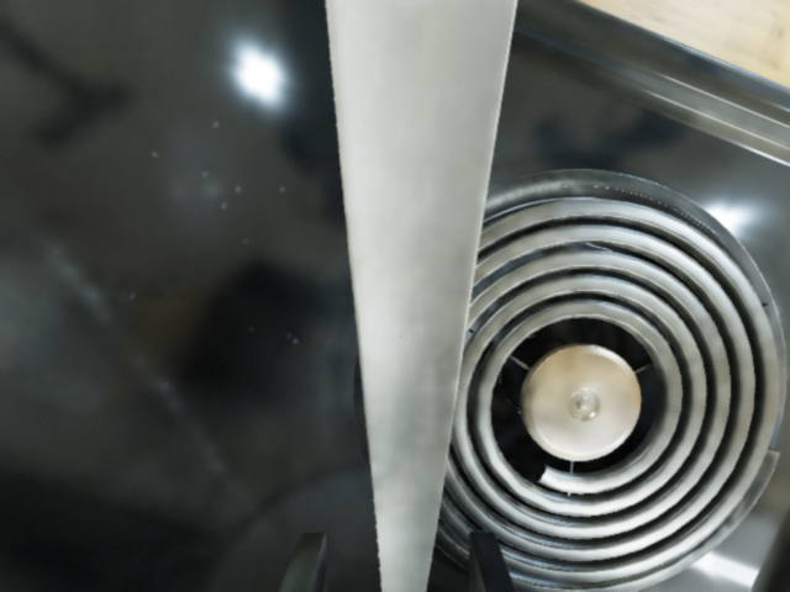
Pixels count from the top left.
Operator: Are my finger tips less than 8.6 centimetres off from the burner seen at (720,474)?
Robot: no
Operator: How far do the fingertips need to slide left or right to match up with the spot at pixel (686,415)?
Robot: Just about 14.0 centimetres to the right.
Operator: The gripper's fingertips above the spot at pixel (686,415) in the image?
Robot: No.
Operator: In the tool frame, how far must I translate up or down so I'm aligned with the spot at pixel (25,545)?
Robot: Move 6.2 centimetres down.
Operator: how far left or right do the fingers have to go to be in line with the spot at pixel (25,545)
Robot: Just about 19.8 centimetres to the left.
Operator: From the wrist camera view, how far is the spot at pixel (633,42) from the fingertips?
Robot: Estimated at 22.8 centimetres.
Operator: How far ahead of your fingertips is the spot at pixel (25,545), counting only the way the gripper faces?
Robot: 6.5 centimetres or so.
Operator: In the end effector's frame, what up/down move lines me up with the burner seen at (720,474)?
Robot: Shift 1.4 centimetres down.
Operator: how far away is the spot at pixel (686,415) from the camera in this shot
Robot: Maybe 14.7 centimetres.
